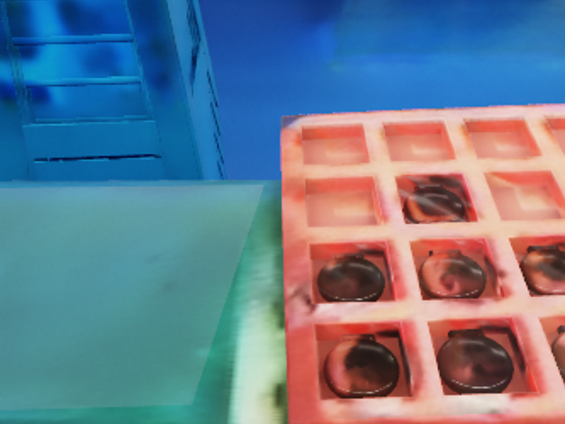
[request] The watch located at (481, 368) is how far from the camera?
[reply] about 0.42 m
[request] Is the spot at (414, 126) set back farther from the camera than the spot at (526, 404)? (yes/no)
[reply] yes
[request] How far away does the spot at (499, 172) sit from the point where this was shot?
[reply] about 0.56 m
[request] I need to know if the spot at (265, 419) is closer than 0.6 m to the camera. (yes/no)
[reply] yes
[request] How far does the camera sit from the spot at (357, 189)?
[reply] about 0.57 m
